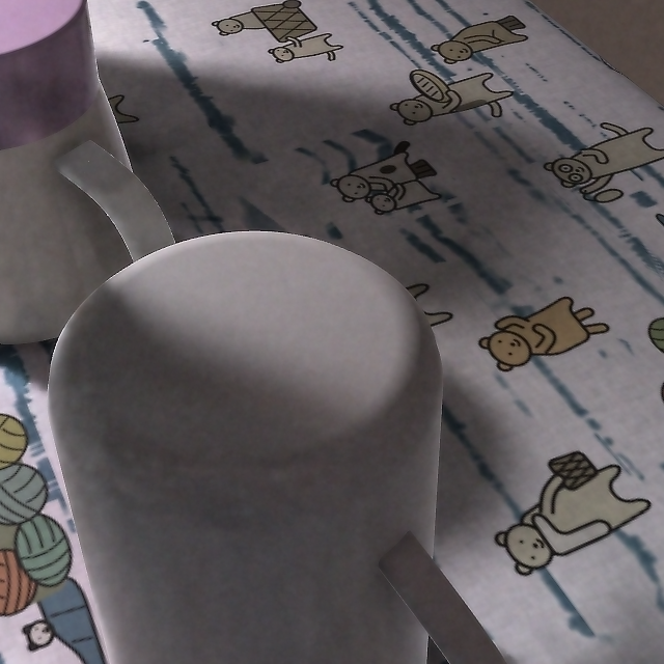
**Question:** Need to know the nearer one: the point at column 73, row 195 or the white mug near column 259, row 394. Return JSON.
**Answer:** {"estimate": "white mug near column 259, row 394"}

**Question:** Give me the range from the camera to the point at column 387, row 485. (in cm) Return JSON.
**Answer:** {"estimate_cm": 20.4}

**Question:** Estimate how far from the lens the point at column 326, row 645 is. (in cm) Return JSON.
**Answer:** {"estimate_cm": 22.6}

**Question:** From this vantage point, how far off is the point at column 267, row 241, in cm? Return JSON.
**Answer:** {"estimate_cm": 23.8}

**Question:** distance from the point at column 191, row 576 to the point at column 326, row 645, in cm? Return JSON.
**Answer:** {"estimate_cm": 3.6}

**Question:** Give me the range from the camera to the point at column 60, row 202. (in cm) Return JSON.
**Answer:** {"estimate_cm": 35.3}

**Question:** Not the pixel distance, the real one: how far is the point at column 29, row 91 from the white mug near column 259, row 394, in cm? Return JSON.
**Answer:** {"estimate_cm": 16.3}

